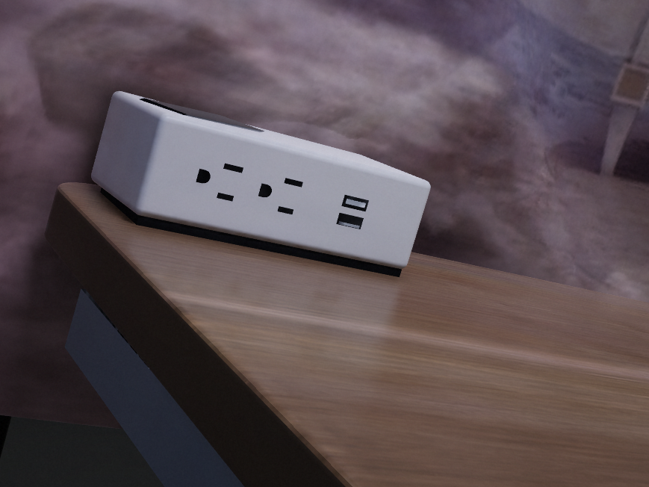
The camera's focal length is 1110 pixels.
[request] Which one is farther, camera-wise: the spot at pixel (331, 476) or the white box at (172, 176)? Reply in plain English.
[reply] The white box at (172, 176) is further away.
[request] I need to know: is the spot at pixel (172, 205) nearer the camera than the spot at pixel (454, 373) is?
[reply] No.
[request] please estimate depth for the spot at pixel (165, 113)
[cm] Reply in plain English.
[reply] Roughly 45.6 cm from the viewpoint.
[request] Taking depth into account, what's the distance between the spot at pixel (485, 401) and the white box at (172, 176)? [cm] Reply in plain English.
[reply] It's about 17.4 cm.
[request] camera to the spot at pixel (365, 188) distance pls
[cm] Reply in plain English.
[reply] Close to 50.6 cm.
